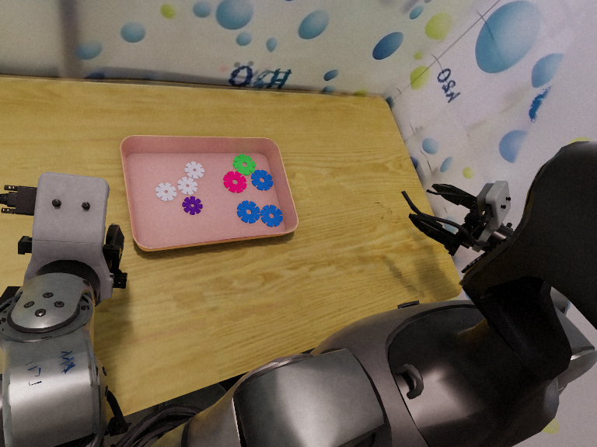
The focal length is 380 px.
real width of the pink storage tray located at (155, 167) = 17.8 centimetres
the pink storage tray located at (155, 167) measured length = 26.2 centimetres
depth at the pink storage tray located at (155, 167) = 60.2 centimetres
